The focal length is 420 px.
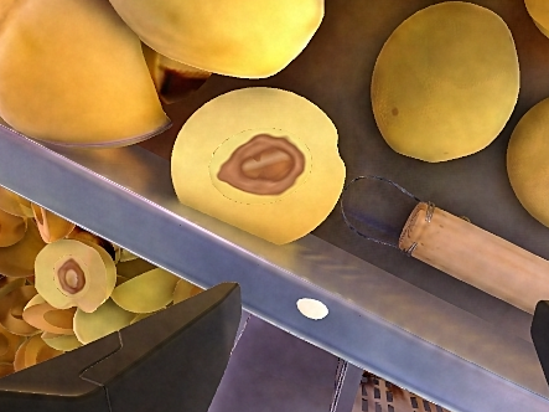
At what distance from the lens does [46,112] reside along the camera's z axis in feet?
0.48

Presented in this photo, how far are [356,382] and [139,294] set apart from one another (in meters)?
0.21

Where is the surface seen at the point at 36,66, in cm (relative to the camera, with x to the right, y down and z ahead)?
(-6.6, -3.9, 13.9)

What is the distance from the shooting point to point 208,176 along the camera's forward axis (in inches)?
6.47

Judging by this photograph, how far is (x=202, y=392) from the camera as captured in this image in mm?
88

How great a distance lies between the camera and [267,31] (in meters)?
0.13

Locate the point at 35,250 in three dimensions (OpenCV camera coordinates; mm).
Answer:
(-244, 50, 492)

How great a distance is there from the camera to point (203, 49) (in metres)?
0.14

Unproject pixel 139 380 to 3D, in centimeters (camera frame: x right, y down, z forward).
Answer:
(-2.0, 2.7, 6.7)

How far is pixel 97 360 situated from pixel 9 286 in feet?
1.82

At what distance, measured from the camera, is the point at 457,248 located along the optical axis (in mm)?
156

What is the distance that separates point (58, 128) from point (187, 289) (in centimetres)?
28.3

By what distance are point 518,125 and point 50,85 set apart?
0.17 meters

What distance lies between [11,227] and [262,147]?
383 mm

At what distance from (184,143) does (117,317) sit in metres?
0.30

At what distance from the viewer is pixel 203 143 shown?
16.6 centimetres

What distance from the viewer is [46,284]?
402 mm

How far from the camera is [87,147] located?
0.17 m
